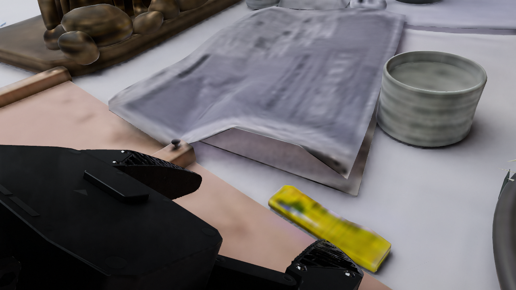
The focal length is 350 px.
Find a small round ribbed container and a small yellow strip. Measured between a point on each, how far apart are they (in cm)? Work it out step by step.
Small round ribbed container: pixel (439, 110), depth ≈ 28.6 cm
Small yellow strip: pixel (336, 227), depth ≈ 24.3 cm
Difference in the image plane ≈ 12.7 cm
Depth difference = 28.6 − 24.3 = 4.3 cm
Straight-line distance = √(difference in the image plane² + depth difference²) = √(12.7² + 4.3²) = 13.4 cm
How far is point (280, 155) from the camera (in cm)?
31.8
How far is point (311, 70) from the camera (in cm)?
41.0
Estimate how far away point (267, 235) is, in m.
0.247
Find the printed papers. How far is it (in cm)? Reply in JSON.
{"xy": [238, 86], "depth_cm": 41.1}
